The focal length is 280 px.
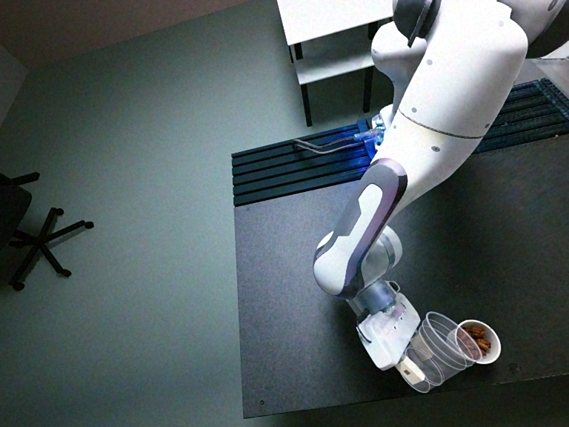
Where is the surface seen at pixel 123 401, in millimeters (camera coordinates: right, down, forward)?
(-853, 994, 1458)

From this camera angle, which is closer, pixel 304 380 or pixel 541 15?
pixel 541 15

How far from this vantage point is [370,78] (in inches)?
72.49

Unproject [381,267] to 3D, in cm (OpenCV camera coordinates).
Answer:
(16.5, 9.3, 47.1)

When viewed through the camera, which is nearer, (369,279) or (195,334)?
(369,279)

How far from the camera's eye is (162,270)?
1785mm

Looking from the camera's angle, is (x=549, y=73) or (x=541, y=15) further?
(x=549, y=73)

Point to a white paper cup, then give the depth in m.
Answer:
[491, 358], 0.561 m

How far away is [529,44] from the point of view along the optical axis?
1.078 feet

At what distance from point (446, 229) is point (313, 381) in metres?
0.55

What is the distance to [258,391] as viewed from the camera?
68.4 centimetres

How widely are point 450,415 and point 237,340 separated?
1033mm

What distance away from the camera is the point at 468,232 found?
0.77m

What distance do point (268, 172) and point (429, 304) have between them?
651 mm

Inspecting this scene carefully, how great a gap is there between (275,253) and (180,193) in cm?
145.7

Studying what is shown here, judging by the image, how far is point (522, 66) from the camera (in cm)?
124.5

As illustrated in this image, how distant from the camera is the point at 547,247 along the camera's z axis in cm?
71.3

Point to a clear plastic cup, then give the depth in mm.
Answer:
(435, 356), 465 mm

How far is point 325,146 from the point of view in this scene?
0.87 meters
